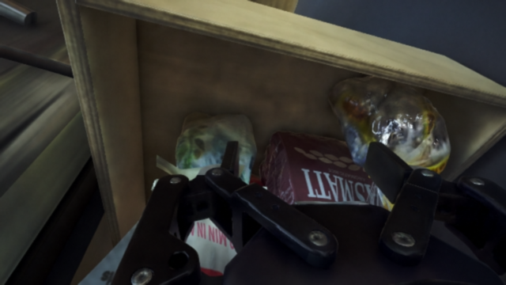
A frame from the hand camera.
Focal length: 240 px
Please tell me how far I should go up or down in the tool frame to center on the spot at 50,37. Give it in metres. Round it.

0.07 up

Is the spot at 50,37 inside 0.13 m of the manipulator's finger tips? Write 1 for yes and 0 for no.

0

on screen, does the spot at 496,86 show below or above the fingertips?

above

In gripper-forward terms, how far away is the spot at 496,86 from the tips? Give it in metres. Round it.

0.04

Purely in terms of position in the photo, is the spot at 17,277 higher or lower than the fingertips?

lower

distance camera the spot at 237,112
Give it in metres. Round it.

0.27

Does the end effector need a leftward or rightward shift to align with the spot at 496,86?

right

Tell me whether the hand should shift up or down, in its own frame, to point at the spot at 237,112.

down

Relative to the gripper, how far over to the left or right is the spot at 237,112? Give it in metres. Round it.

0.05 left

